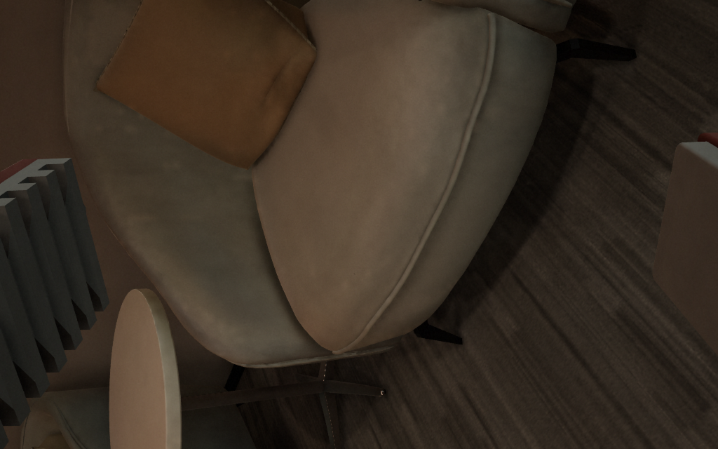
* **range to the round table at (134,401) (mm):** 1425
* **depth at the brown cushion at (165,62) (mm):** 1129
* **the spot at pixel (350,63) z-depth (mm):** 951
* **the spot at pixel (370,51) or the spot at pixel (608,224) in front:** spot at pixel (370,51)
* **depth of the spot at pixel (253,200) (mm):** 1427
